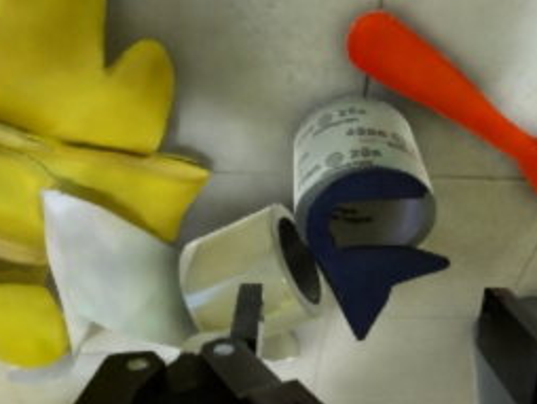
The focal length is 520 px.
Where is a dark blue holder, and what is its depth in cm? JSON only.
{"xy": [364, 159], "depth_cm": 18.1}
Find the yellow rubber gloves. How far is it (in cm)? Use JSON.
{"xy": [34, 60], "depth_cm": 16.4}
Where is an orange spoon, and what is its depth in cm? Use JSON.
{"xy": [398, 51], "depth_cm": 19.7}
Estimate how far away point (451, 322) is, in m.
0.33
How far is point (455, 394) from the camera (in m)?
0.39
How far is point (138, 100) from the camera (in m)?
0.18
